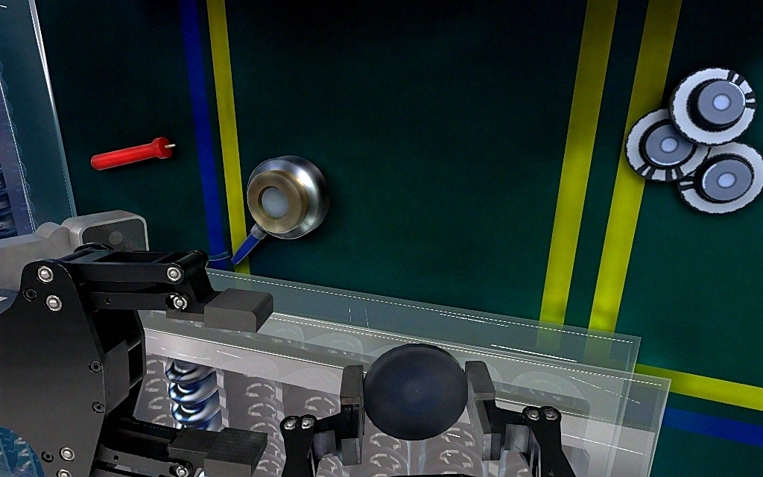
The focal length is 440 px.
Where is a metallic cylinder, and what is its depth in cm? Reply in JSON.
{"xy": [290, 197], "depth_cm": 29.8}
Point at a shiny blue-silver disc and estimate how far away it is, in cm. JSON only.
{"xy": [191, 372], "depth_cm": 32.0}
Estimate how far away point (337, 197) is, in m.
0.32
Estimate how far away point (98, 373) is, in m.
0.15
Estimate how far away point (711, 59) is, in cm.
23.0
